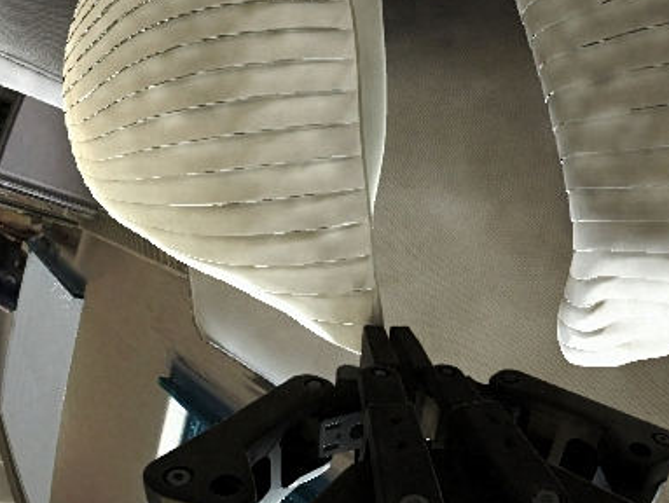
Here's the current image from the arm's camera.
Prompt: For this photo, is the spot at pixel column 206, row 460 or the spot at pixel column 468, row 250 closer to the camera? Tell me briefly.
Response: Pretty sure it's the spot at pixel column 206, row 460.

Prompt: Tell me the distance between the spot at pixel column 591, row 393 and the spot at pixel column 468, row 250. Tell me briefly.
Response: Straight line: 13cm.

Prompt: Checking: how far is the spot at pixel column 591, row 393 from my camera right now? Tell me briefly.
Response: The spot at pixel column 591, row 393 sits about 25cm away.

